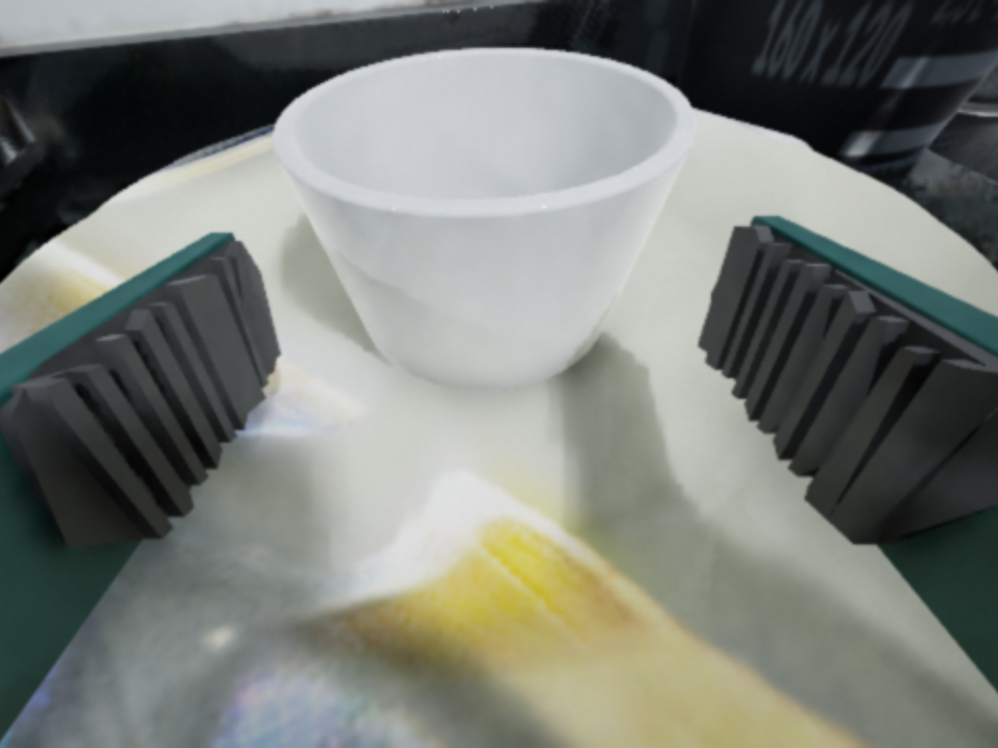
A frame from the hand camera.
Not the length, the width: how wide is the white ramekin located at (508, 152)? (in cm) Reply in plain English.
It's about 7.5 centimeters across.

Find the distance between the white ramekin located at (508, 152) and the camera. (in cm) Reply in plain English.
Its depth is about 12.6 centimeters.

